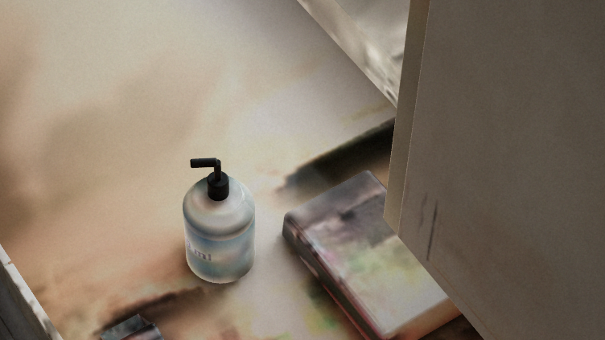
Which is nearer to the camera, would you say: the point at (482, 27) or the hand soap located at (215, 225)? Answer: the point at (482, 27)
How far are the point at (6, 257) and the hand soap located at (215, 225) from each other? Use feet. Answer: approx. 0.9 feet
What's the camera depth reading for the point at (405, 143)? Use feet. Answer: approx. 3.8 feet
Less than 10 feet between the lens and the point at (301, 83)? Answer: yep
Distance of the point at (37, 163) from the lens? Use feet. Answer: approx. 5.7 feet
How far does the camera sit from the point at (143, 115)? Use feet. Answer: approx. 5.9 feet
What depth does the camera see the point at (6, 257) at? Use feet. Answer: approx. 5.4 feet
